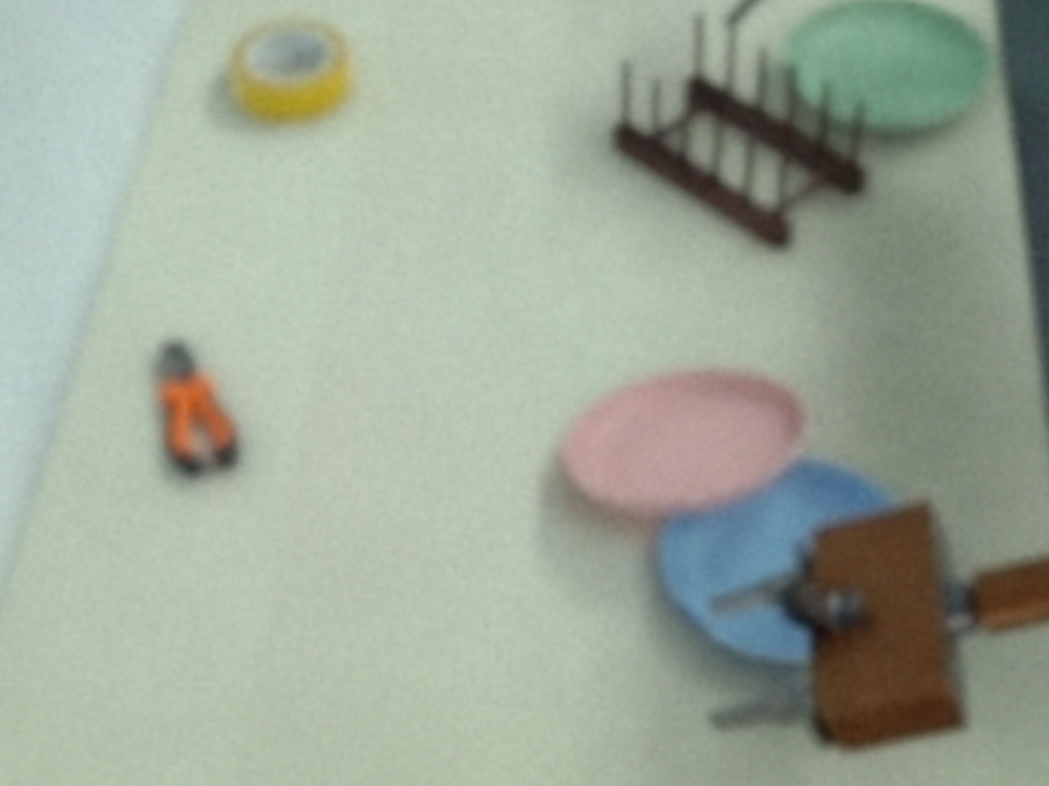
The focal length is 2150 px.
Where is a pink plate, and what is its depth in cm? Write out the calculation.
Position in the image: (715, 421)
Edge pixels: (564, 441), (801, 441)
Apparent size = 801 − 564 = 237 px
Actual size ≈ 18.7 cm
Distance from the camera = focal length × actual size / apparent size = 2150 × 18.7 / 237 = 169.6 cm
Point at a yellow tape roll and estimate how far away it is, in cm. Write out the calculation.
Position in the image: (272, 108)
Edge pixels: (231, 78), (349, 64)
Apparent size = √((349 − 231)² + (78 − 64)²) = 119 px
Actual size ≈ 11.2 cm
Distance from the camera = focal length × actual size / apparent size = 2150 × 11.2 / 119 = 202.4 cm
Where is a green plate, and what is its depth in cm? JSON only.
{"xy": [843, 44], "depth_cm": 207.3}
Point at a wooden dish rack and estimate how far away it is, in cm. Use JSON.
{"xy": [773, 129], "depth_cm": 196.4}
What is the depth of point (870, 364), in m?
1.782
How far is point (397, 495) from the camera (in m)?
1.700
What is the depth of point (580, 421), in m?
1.721
